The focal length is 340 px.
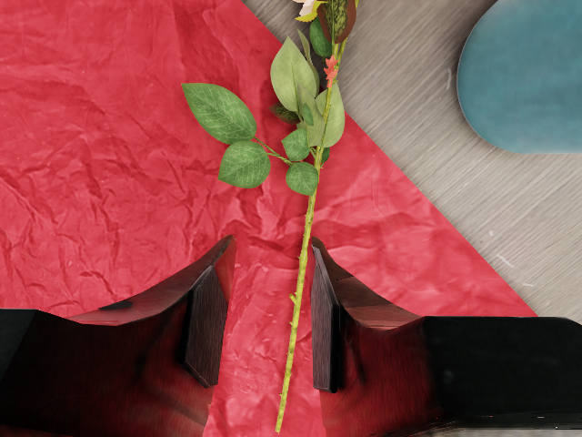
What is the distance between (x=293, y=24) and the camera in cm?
22.2

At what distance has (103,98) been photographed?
0.24 m

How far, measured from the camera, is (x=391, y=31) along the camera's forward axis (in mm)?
219

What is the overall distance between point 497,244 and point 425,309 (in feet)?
0.23

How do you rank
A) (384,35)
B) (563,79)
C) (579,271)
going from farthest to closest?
(579,271) > (384,35) > (563,79)

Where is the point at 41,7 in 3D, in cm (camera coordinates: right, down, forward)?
(-16.6, -14.0, 22.6)

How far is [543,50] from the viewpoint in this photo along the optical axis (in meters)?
0.14

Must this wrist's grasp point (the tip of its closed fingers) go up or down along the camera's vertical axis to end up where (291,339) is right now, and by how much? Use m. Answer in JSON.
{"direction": "down", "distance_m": 0.087}

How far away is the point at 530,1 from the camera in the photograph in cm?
15.9

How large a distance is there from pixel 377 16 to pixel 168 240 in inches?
8.39

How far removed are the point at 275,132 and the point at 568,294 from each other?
24.9cm

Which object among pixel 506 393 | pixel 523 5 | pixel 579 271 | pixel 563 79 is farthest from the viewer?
pixel 579 271

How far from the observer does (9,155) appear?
0.25m

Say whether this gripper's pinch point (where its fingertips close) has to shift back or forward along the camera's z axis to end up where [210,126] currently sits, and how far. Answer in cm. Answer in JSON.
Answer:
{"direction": "forward", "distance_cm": 5.6}

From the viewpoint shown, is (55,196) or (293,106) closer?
(293,106)

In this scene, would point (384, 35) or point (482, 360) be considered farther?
point (384, 35)

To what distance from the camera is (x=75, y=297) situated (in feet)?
0.90

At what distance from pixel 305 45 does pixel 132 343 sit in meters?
0.19

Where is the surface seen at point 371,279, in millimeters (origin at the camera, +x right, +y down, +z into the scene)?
(61, 46, 259)

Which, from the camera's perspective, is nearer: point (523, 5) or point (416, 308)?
point (523, 5)

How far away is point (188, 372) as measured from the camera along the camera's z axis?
0.09 m

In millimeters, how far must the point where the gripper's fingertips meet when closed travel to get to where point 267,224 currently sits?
109

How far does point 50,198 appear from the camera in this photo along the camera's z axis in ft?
0.84

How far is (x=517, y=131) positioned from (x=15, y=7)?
12.75 inches

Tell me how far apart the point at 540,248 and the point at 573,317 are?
0.211 ft

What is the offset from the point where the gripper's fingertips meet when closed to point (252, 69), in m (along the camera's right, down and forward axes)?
(-0.016, -0.104, 0.081)

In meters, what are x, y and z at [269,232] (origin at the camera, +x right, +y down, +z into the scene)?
(-0.016, 0.011, 0.255)
